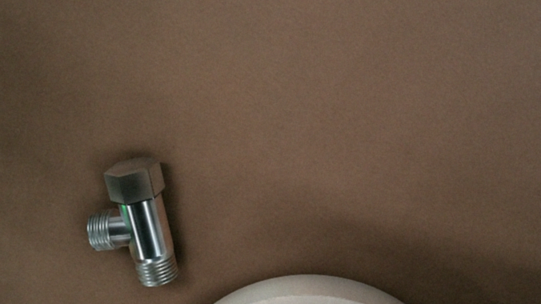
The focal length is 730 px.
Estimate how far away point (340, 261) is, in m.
0.358
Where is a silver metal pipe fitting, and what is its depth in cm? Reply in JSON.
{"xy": [145, 202], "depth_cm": 33.3}
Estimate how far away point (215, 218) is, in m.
0.356
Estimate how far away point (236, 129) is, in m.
0.345
